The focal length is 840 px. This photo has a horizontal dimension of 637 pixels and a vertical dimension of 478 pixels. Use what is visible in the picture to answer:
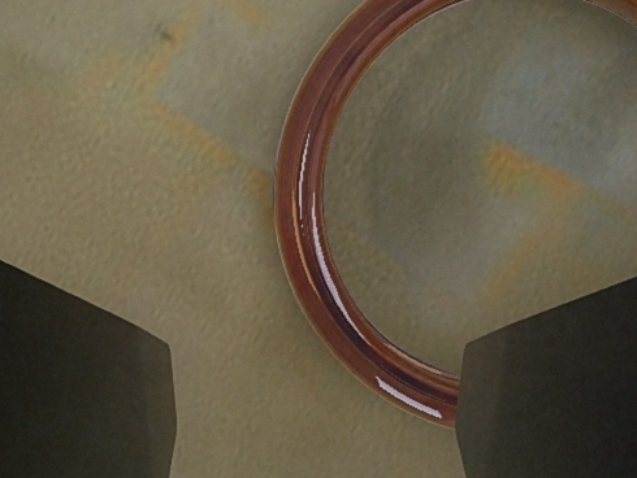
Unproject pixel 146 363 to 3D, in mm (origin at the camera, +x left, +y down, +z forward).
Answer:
(15, 11, 72)

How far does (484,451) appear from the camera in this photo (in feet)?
0.254

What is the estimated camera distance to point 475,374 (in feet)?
0.267

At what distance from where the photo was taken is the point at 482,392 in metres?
0.078

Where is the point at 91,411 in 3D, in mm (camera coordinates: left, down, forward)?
(15, 12, 55)

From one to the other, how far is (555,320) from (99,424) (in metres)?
0.032

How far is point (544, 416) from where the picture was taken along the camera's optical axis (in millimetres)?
61

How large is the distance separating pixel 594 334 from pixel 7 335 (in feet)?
0.111

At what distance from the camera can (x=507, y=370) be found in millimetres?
69

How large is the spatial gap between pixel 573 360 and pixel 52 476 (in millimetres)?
33

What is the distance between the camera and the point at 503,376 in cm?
7.0

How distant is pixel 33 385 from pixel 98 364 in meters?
0.012

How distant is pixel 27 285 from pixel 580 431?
0.115 feet

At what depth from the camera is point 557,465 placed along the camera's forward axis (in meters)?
0.058

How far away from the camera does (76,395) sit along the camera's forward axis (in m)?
0.052

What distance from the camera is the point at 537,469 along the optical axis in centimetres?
6.3

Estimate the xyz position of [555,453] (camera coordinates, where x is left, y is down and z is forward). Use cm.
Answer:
(-1.6, 1.5, 5.9)
